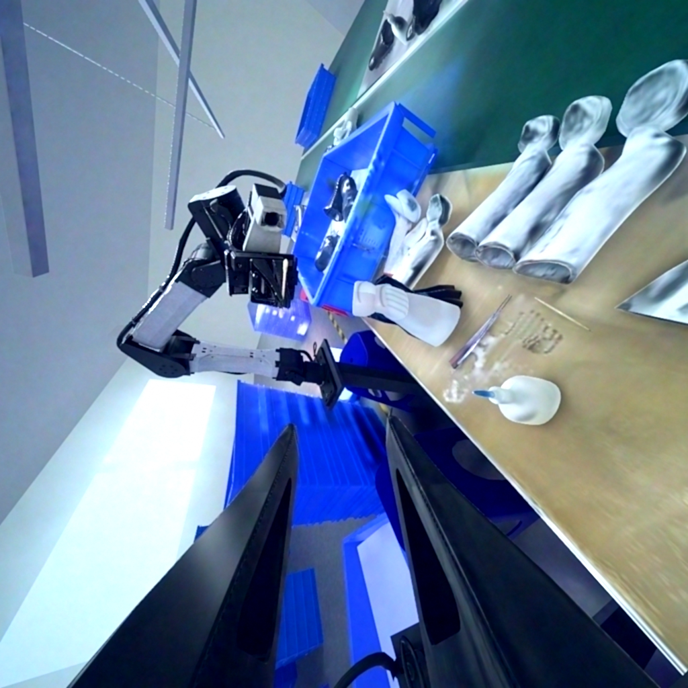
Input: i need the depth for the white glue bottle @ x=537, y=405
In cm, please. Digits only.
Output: 20.3
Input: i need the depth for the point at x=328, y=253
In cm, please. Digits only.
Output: 79.0
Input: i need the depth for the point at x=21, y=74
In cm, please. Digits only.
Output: 38.5
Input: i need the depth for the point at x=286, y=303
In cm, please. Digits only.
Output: 29.3
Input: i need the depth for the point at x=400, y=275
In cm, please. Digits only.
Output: 41.1
